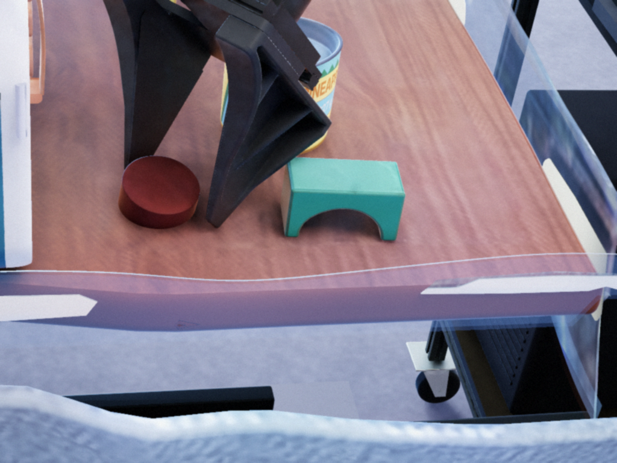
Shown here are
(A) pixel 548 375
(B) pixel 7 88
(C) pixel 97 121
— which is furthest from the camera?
(A) pixel 548 375

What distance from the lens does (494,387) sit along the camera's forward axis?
1341mm

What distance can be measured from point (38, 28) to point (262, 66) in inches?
9.90

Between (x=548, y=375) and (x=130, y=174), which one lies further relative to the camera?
(x=548, y=375)

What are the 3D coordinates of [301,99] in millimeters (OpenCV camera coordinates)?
(-3, -65, 622)

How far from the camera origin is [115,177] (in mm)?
678

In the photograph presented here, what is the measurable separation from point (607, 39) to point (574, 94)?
0.294 meters

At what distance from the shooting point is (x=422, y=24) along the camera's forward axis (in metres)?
0.860

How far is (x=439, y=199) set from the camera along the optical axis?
69.9 cm

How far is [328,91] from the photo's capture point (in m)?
0.705

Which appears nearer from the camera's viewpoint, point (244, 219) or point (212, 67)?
point (244, 219)

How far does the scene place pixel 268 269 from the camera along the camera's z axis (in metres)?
0.633

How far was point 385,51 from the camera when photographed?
0.824 metres

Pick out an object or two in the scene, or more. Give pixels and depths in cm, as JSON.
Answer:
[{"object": "dark red disc", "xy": [149, 179], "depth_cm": 65.3}, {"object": "green block", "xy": [353, 188], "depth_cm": 64.2}]

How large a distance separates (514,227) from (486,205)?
2.3 cm

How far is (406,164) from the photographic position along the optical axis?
0.723 m

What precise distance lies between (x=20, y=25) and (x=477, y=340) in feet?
3.138

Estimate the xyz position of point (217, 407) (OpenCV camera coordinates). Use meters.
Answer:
(-0.105, 0.202, 1.443)
